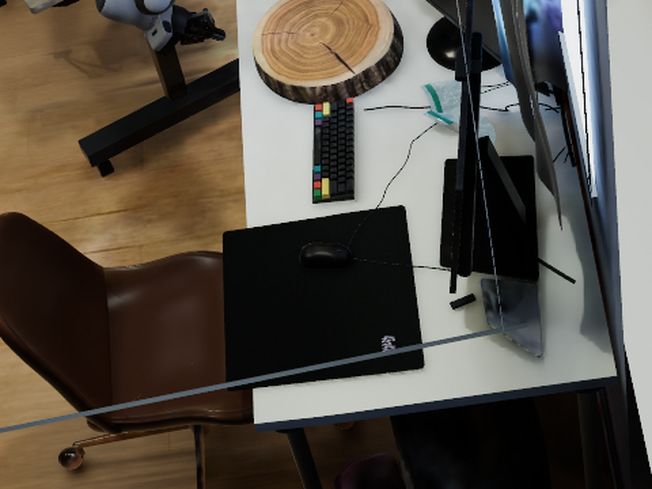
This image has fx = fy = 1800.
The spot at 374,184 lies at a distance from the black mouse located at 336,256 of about 0.24 meters.
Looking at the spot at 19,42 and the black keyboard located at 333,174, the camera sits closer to the black keyboard located at 333,174.
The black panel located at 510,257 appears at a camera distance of 3.89 meters.
